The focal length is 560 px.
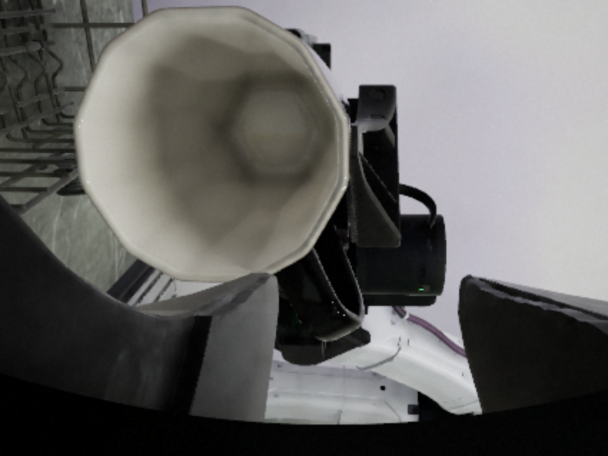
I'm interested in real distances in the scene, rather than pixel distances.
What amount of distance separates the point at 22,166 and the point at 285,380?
1.060 ft

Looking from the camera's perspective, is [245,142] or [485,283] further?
[245,142]

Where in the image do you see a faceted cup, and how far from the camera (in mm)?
(199, 120), 257 mm

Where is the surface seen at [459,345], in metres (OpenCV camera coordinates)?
(0.148, 0.111, 0.528)

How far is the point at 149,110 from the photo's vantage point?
21.4 cm

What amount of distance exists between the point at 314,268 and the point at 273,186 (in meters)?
0.094

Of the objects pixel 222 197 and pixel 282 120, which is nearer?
pixel 222 197

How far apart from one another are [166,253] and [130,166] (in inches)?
1.49

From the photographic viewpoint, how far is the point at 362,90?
318 mm

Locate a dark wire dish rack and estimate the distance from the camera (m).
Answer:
(69,162), 0.408 m

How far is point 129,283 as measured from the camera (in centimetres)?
76.9

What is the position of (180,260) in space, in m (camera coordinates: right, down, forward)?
(-0.041, 0.011, 0.188)

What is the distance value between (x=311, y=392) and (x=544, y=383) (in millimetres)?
524

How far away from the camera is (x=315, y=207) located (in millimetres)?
218

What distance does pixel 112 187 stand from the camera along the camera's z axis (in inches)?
7.40

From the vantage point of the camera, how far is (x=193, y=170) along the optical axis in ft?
0.816

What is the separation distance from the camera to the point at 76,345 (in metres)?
0.039

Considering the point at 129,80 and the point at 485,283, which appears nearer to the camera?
the point at 485,283

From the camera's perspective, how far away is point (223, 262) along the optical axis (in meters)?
0.191
